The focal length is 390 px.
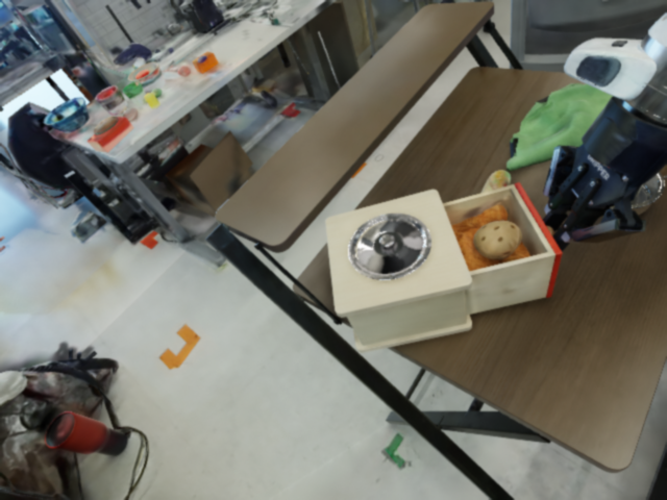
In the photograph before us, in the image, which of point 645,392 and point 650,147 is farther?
point 645,392

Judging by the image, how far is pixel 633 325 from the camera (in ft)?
1.440

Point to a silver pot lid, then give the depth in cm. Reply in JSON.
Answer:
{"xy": [375, 249], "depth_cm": 46.2}

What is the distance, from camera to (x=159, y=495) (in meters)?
1.183

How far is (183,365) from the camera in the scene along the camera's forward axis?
4.749 feet

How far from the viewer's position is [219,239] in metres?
0.548

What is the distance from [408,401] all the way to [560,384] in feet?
0.977

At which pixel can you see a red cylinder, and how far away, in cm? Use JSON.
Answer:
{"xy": [85, 429], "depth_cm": 117.1}

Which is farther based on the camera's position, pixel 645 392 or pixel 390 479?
pixel 390 479

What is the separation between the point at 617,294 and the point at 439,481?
76.5 centimetres

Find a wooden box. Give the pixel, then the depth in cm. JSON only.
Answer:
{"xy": [444, 302], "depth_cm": 44.2}

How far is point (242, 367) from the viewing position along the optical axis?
137.2cm

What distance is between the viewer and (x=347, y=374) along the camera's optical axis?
4.091 ft

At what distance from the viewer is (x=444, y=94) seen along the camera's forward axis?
2013 mm

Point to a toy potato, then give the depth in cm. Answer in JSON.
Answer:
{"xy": [500, 242], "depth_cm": 44.3}

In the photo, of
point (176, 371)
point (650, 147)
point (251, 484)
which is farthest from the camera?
point (176, 371)

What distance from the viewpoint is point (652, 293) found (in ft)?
1.488

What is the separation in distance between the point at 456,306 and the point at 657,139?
23.9 cm

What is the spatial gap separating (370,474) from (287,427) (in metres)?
0.286

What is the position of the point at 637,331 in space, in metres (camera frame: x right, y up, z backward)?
(0.335, -0.090, -0.434)

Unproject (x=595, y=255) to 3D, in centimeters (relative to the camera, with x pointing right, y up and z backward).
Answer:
(33.4, -0.7, -50.2)
